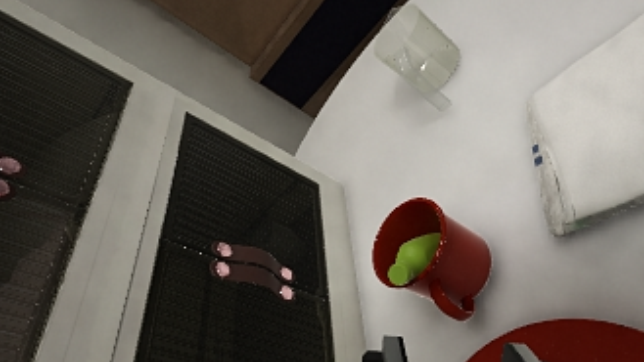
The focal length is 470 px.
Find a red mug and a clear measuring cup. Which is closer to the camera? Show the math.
Red mug: pixel (457, 253), depth ≈ 40.9 cm
Clear measuring cup: pixel (419, 42), depth ≈ 56.8 cm
Comparison: 40.9 < 56.8
Closer to the camera: red mug
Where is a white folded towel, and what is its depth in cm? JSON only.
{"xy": [611, 157], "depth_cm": 37.5}
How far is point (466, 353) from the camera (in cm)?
43.2
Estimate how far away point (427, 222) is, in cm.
47.1
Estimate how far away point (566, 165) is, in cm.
40.2
